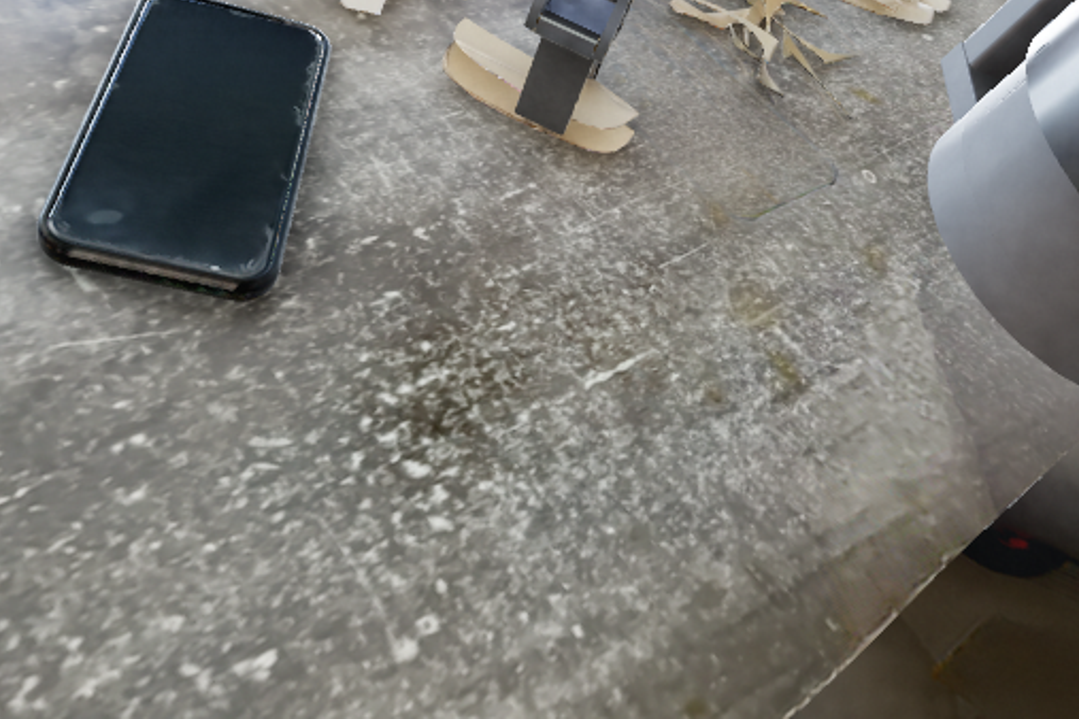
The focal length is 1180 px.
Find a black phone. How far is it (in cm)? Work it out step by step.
Pixel: (179, 181)
Edge pixels: (83, 119), (303, 170)
Size in pixels = √((303 - 83)² + (170 - 119)²) = 226 px
Physical size ≈ 8.1 cm
Distance from the camera = focal length · physical size / size in pixels = 1180 · 8.1 / 226 = 42.3 cm
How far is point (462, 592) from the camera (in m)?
0.355
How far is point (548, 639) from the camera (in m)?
0.353
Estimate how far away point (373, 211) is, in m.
0.458
